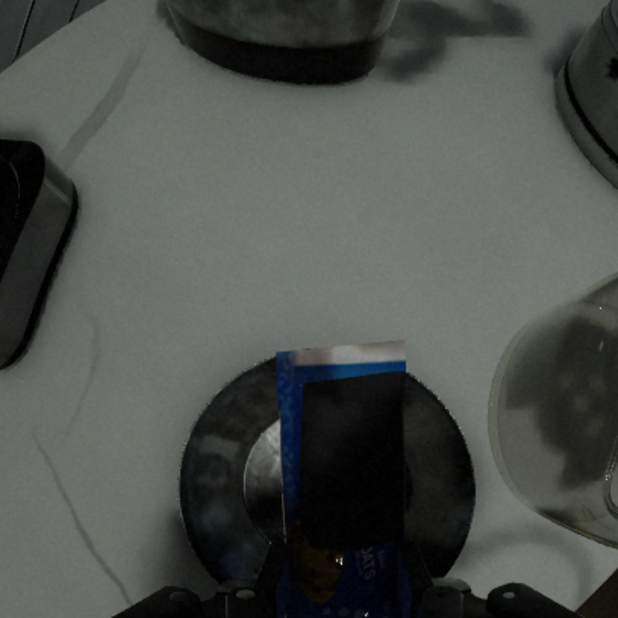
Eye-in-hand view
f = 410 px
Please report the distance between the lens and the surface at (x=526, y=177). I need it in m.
0.224m
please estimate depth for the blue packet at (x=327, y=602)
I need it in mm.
124mm
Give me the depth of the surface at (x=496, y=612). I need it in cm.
8.0cm
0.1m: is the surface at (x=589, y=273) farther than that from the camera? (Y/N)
Y
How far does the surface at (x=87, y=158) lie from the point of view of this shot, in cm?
24.5cm
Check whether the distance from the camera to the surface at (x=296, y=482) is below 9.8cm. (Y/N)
N
